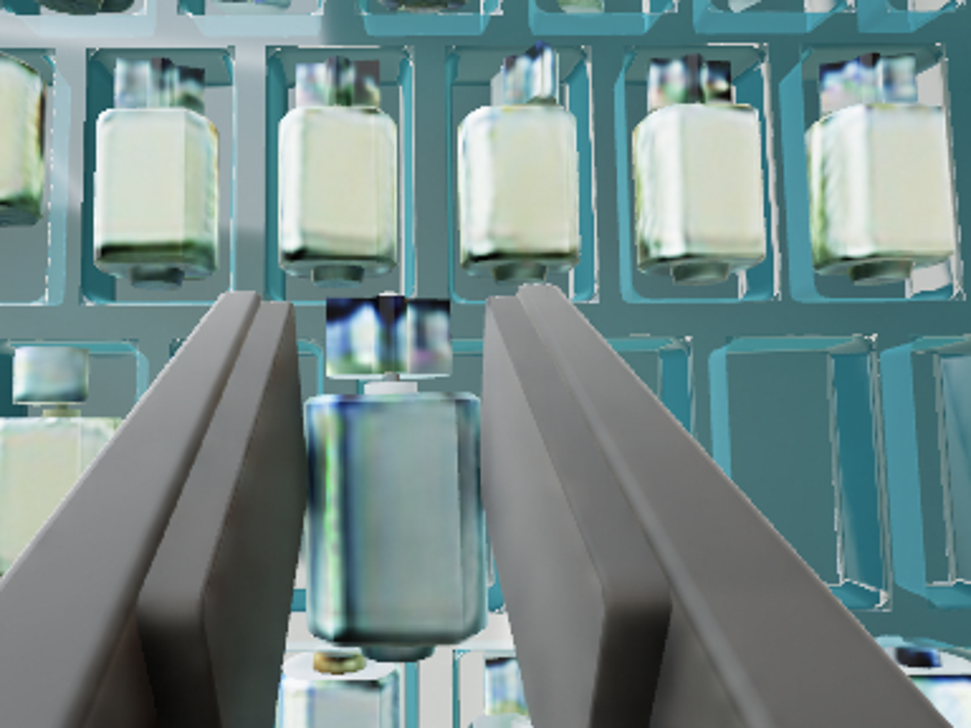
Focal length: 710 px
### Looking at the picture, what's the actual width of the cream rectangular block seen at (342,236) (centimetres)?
1.9 cm.

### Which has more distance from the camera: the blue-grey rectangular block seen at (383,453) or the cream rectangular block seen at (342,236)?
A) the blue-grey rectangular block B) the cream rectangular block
B

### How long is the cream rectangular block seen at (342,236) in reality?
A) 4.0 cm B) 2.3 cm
A

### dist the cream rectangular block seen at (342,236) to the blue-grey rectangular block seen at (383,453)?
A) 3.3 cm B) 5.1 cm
B

